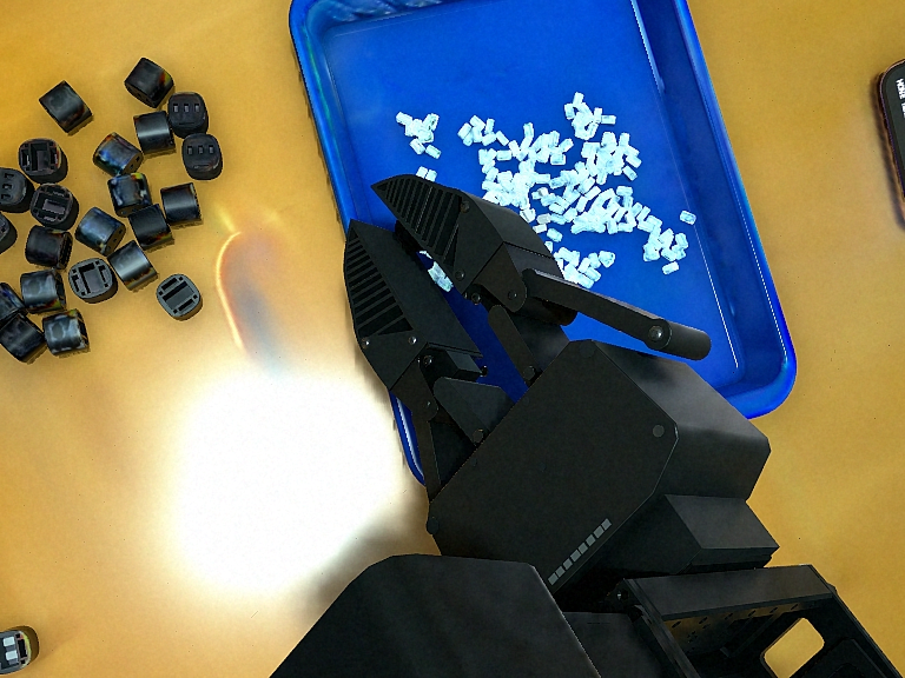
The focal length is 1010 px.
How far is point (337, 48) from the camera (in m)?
0.424
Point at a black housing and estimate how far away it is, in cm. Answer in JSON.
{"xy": [133, 270], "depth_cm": 38.8}
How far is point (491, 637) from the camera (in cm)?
17.3
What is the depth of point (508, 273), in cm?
30.2
